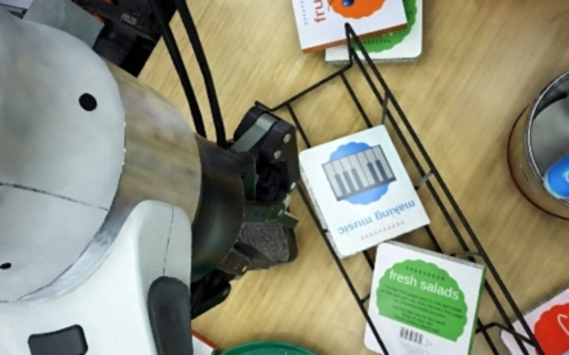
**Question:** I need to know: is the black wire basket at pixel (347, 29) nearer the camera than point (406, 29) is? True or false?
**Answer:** True

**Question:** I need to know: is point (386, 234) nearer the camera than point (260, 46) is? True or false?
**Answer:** True

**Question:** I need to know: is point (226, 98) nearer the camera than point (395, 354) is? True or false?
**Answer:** False

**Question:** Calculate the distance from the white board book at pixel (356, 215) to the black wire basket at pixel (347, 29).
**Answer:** 155 mm

